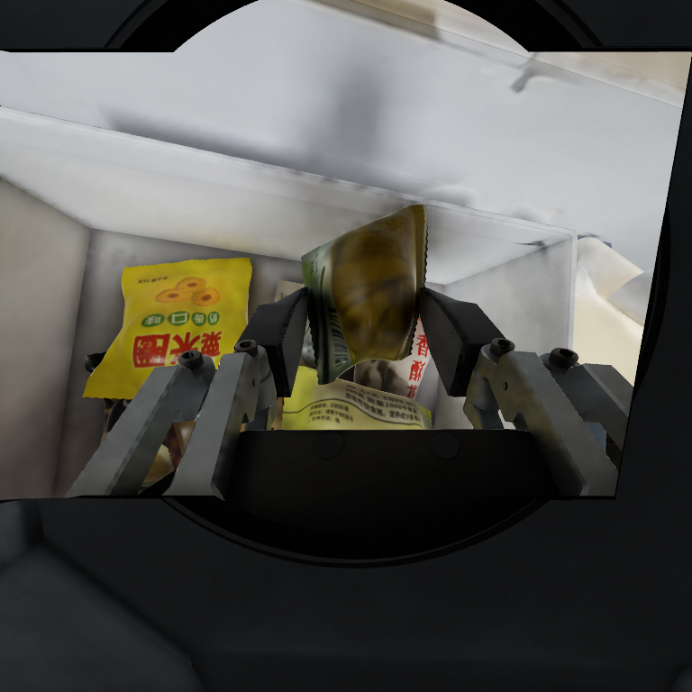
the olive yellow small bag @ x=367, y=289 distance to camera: 9.9 centimeters.
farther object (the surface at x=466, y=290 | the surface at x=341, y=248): The surface at x=466, y=290.
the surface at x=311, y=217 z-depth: 15.2 centimeters.
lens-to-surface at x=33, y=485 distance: 18.1 centimeters.
